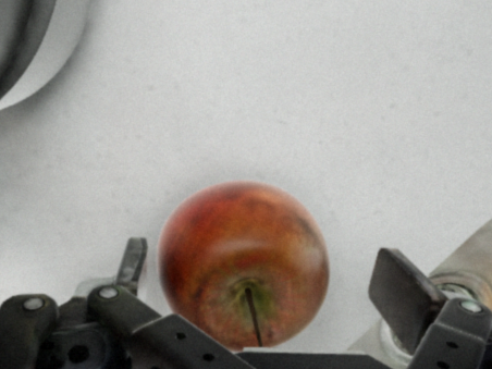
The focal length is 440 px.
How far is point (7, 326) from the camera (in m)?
0.101
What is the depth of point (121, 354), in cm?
12.0
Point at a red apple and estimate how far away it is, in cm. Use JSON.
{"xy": [244, 257], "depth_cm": 14.1}
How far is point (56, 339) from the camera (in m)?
0.109
